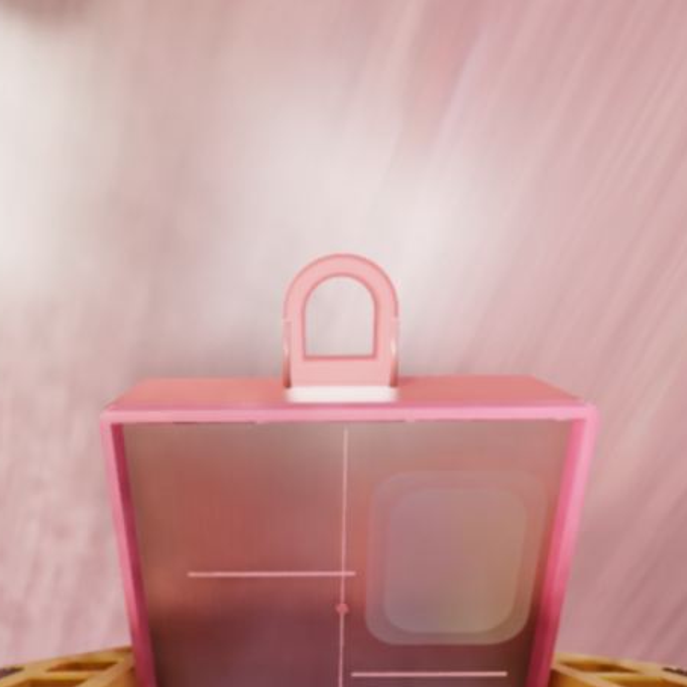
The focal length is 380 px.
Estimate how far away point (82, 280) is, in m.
0.116
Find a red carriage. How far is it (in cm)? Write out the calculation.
Location: (368, 542)
Edges: (124, 598), (564, 598)
Size in the image = 564 − 124 = 440 px
True size ≈ 7.3 cm
Distance from the camera = focal length × true size / size in the image = 380 × 7.3 / 440 = 6.3 cm
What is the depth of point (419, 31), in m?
0.099
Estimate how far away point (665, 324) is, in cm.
11.6
